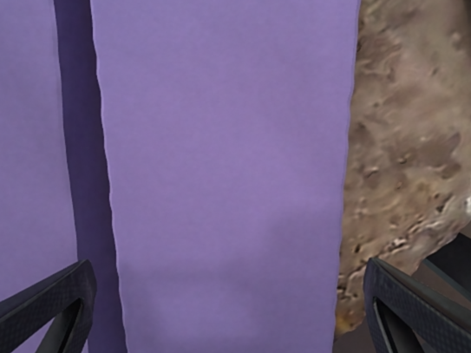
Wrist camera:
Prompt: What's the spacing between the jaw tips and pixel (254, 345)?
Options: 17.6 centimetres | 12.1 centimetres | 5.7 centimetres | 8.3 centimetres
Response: 5.7 centimetres

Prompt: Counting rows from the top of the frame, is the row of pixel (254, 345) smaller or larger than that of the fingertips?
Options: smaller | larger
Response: larger

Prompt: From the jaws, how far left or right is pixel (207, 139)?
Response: Left by 0.8 centimetres.

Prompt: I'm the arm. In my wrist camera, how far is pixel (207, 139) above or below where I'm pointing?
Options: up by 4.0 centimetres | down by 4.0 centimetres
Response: up by 4.0 centimetres

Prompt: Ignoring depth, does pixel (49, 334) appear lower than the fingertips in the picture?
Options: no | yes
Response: yes

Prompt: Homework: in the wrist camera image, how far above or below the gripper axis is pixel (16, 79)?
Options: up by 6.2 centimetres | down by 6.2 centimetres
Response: up by 6.2 centimetres

